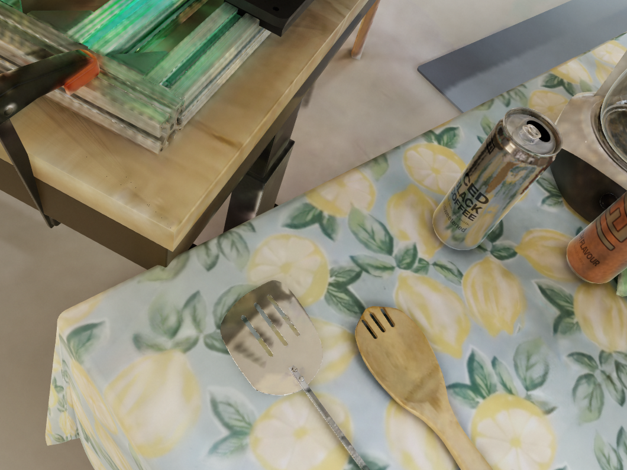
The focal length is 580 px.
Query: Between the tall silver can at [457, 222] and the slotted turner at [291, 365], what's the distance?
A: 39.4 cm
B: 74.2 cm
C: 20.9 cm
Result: C
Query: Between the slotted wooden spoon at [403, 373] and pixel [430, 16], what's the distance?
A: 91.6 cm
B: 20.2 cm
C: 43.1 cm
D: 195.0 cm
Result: D
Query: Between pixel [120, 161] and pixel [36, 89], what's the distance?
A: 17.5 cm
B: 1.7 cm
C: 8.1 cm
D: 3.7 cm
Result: C
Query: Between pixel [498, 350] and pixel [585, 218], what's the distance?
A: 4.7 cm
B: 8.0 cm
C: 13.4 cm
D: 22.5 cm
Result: D
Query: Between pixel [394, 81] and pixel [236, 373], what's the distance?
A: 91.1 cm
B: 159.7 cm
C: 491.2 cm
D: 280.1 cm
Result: B
